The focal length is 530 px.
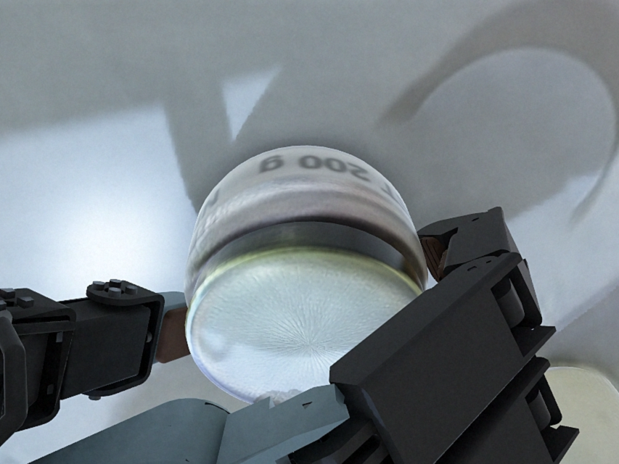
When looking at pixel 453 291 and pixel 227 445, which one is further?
pixel 453 291

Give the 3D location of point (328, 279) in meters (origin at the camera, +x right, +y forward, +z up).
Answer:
(0.005, 0.142, -0.013)

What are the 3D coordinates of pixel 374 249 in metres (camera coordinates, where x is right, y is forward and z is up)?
(0.017, 0.145, -0.005)

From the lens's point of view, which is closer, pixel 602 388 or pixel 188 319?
pixel 188 319

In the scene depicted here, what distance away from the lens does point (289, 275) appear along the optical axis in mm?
141

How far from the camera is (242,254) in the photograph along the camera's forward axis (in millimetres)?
139

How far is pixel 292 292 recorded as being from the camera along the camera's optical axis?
144 millimetres

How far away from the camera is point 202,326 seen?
0.15 meters

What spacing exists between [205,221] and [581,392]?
18.7 cm

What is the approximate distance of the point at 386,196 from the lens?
0.563 feet

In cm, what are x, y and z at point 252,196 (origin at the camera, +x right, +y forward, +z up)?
(-1.7, 15.9, 1.1)

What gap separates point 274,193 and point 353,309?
41mm

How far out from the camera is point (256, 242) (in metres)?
0.14

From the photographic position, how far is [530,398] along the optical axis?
0.13 meters

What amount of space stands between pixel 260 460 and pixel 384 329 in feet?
0.13

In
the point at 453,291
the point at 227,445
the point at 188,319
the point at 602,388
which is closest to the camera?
the point at 227,445

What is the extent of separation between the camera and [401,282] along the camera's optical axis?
14.5cm

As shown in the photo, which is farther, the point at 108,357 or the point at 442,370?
the point at 108,357

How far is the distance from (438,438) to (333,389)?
21 mm

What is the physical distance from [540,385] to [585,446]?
11.3 cm

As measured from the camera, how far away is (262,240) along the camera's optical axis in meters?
0.14

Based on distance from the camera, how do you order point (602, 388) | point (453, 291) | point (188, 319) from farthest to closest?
point (602, 388) → point (188, 319) → point (453, 291)

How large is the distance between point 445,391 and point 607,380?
19.9 cm
